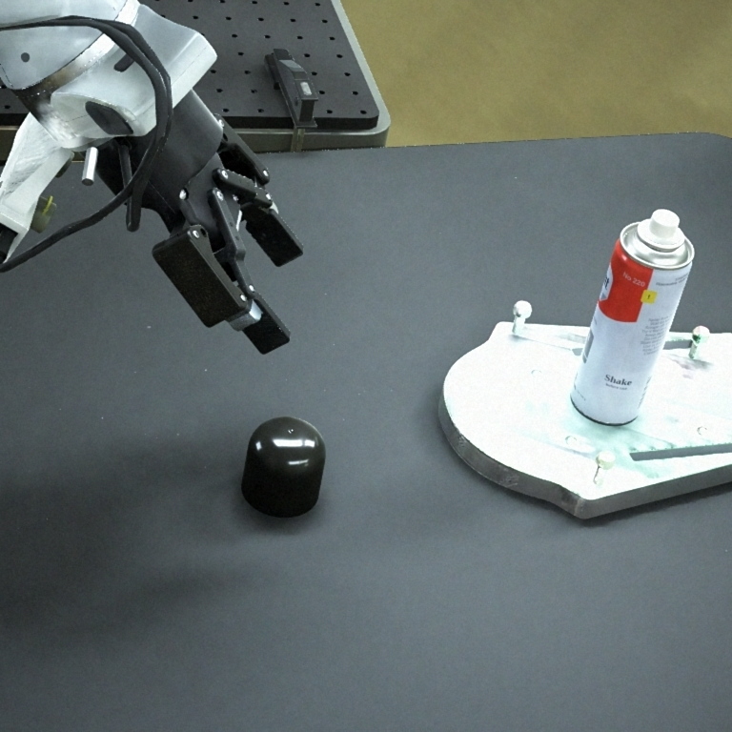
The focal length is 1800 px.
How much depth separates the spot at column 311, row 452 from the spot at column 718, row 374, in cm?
17.7
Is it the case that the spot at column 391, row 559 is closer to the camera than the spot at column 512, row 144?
Yes
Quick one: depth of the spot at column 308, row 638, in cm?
110.4
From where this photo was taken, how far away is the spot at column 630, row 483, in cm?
122.8
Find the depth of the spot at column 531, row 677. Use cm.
110.9
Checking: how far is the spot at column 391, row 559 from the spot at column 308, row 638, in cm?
9.1
